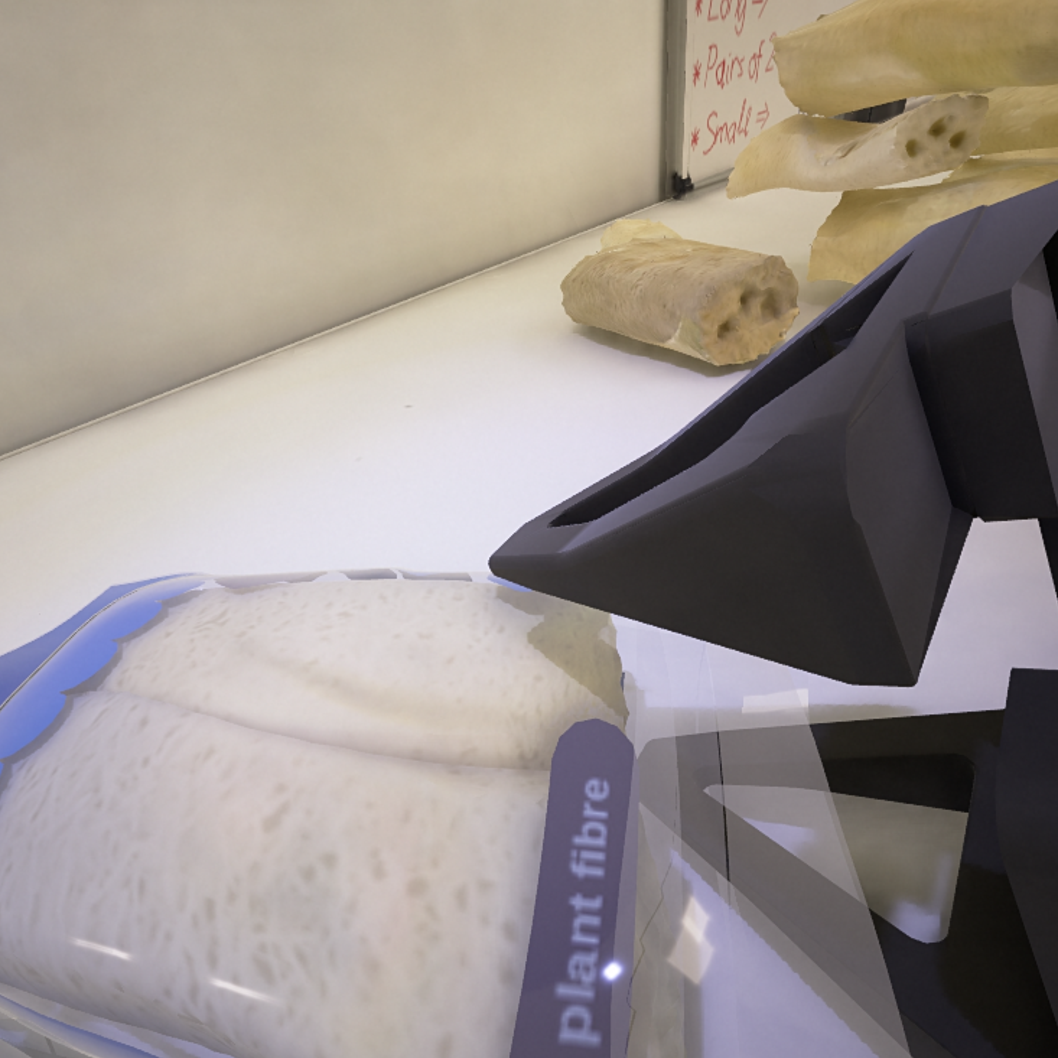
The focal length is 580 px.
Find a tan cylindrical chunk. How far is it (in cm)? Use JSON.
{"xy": [705, 285], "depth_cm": 31.6}
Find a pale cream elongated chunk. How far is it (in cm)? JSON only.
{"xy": [917, 143], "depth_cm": 30.1}
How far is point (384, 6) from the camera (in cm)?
49.5
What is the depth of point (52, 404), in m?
0.456
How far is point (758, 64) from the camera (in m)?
0.780
